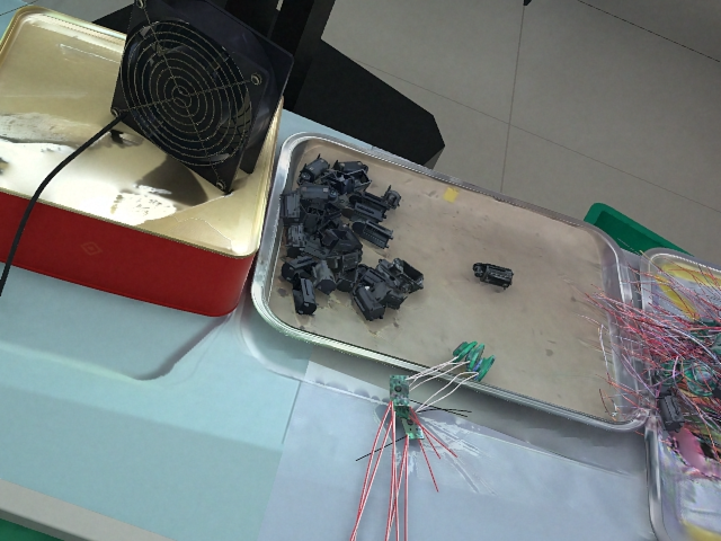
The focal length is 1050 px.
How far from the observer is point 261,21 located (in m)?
1.75

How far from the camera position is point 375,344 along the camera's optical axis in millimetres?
854

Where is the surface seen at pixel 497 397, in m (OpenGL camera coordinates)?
(0.109, -0.101, -0.836)

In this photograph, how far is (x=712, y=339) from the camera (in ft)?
2.97

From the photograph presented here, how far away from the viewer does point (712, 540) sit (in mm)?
826

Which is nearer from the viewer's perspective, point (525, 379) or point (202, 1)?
point (202, 1)

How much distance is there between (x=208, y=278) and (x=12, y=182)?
6.15 inches

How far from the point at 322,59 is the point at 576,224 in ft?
3.60

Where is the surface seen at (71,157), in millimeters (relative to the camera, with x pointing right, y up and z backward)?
(-212, 83, -772)

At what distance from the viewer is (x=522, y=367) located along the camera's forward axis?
89.5cm

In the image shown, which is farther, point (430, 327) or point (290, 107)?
point (290, 107)

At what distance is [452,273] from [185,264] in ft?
0.89

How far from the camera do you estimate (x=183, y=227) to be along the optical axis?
2.569ft

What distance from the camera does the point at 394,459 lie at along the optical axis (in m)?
0.77

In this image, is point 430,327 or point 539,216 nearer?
point 430,327

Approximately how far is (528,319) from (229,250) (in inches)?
11.82

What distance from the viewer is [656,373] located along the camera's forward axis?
0.91 metres
